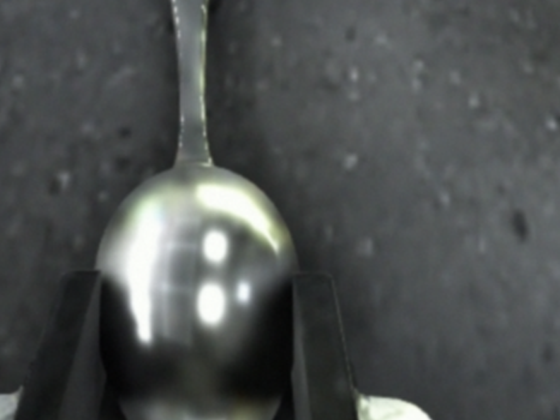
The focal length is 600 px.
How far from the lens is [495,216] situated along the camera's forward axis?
0.451ft

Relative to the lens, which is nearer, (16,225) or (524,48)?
(16,225)

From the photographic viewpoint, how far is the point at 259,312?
10.9 centimetres

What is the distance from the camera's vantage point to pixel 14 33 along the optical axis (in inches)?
5.52

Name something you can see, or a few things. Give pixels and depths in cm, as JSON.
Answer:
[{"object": "silver spoon", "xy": [182, 352], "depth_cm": 10.5}]

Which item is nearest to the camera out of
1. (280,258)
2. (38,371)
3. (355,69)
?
(38,371)

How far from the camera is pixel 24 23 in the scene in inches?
5.56

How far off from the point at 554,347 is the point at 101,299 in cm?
9.3

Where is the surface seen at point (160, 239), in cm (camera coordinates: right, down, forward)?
(-2.2, 0.5, 10.9)

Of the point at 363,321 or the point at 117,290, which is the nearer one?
the point at 117,290

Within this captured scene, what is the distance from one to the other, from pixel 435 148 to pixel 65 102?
0.285ft

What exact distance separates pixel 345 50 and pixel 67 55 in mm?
67

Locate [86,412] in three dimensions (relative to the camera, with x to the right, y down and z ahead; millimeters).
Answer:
(-33, 34, 102)

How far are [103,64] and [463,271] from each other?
0.10 meters

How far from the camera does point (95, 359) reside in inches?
4.23

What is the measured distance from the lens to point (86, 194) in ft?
0.43

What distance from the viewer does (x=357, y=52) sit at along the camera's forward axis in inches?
5.75

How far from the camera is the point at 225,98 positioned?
0.14 meters
